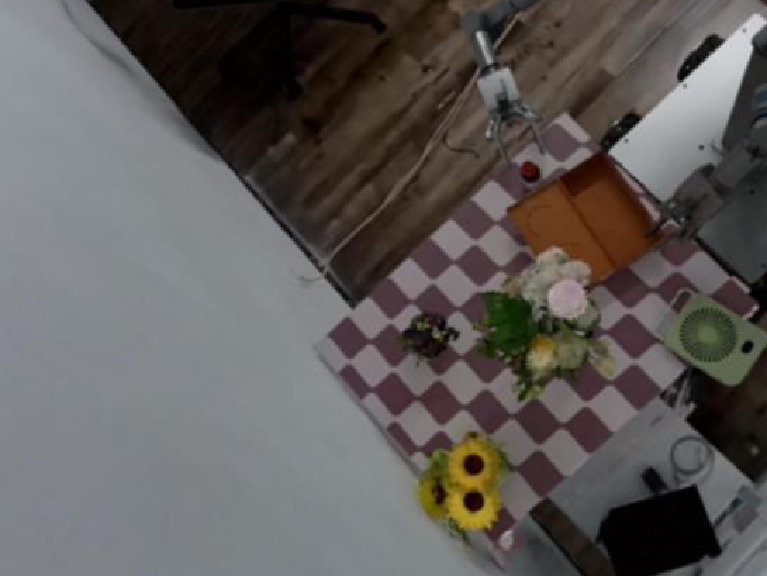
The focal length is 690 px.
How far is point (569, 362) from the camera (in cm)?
123.0
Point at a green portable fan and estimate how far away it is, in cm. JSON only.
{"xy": [721, 340], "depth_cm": 142.1}
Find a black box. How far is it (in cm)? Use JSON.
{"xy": [650, 534], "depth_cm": 166.0}
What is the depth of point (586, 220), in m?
1.504
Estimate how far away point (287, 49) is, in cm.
263.9
